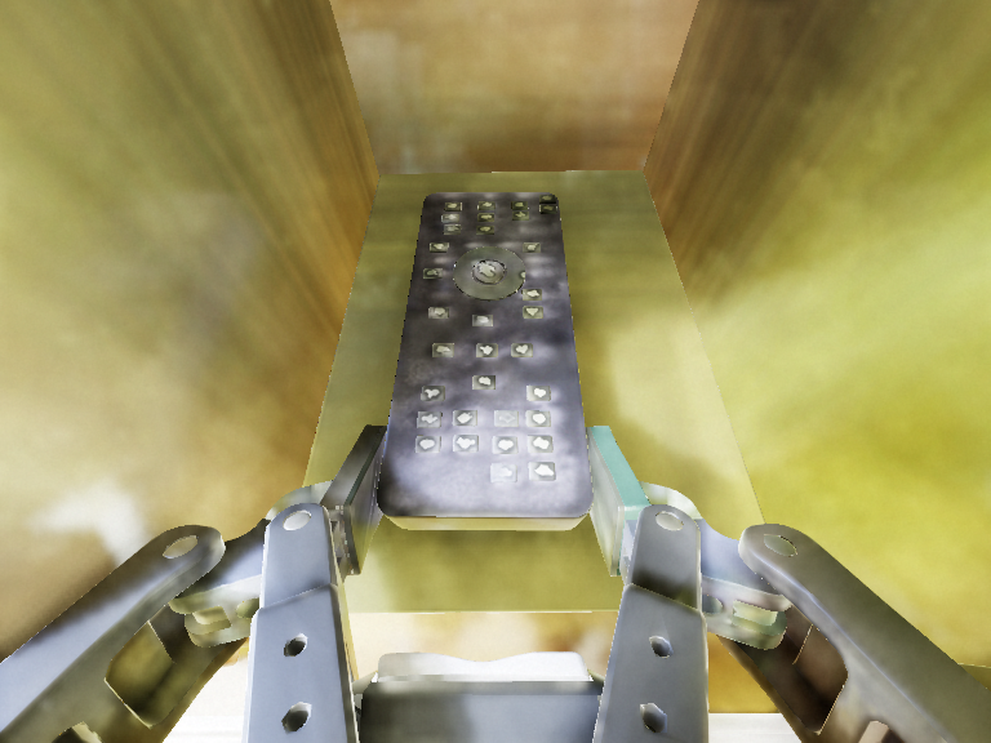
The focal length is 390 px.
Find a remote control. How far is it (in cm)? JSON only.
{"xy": [493, 409], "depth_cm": 11.6}
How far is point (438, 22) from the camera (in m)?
0.180
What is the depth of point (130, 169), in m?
0.077
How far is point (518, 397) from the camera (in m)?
0.118
